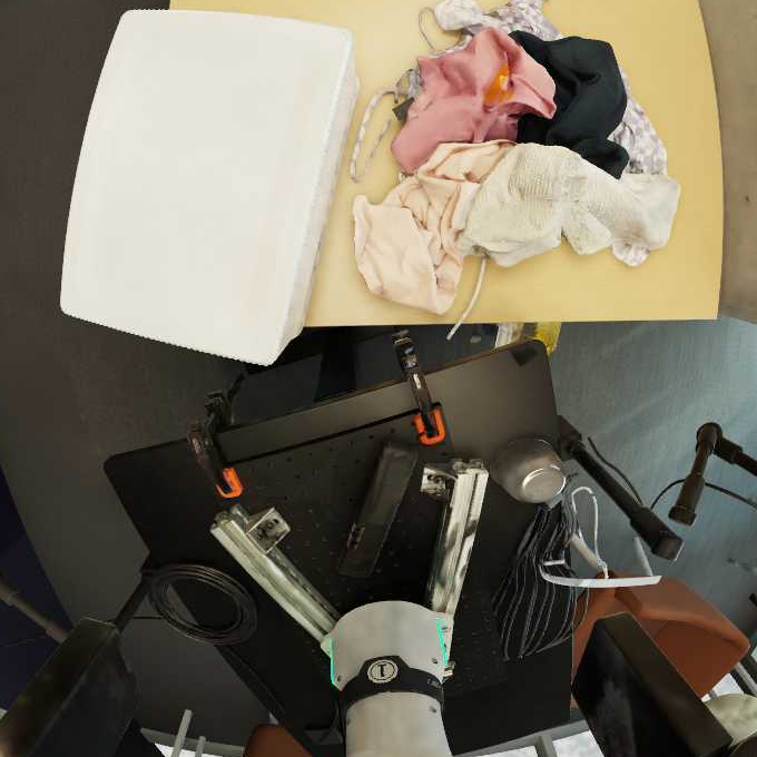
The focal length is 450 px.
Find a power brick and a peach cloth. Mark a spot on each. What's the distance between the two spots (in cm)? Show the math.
Power brick: pixel (366, 540), depth ≈ 50.9 cm
Peach cloth: pixel (428, 268), depth ≈ 54.2 cm
Gap across the image ≈ 34.3 cm
Depth gap = 54.2 - 50.9 = 3.3 cm
Straight-line distance = sqrt(gap across the image^2 + depth gap^2) = sqrt(34.3^2 + 3.3^2) = 34.5 cm
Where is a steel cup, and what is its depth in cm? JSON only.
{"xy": [528, 472], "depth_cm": 47.1}
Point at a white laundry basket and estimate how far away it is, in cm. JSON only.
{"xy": [271, 114], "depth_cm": 41.2}
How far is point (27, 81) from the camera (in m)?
1.185
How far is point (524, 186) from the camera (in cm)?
47.0
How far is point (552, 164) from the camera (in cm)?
43.6
